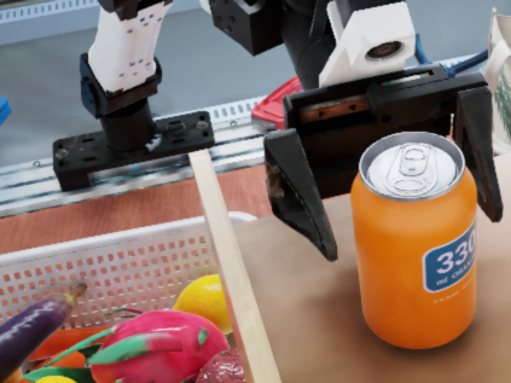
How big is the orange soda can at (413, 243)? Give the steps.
Actual size ~ 12.1 cm
Edge pixels: (413, 131), (413, 349)
Apparent size = 349 - 131 = 218 px
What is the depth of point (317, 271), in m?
0.60
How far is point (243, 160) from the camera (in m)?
1.22
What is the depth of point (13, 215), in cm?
119.9
